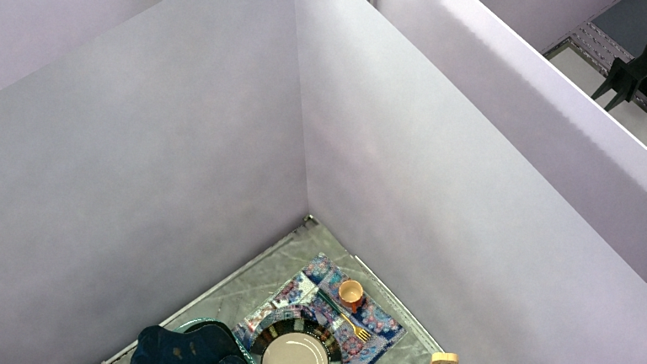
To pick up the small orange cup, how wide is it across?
The small orange cup is roughly 0.06 meters across.
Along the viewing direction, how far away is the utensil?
Seen from the camera, the utensil lies at a depth of 2.34 meters.
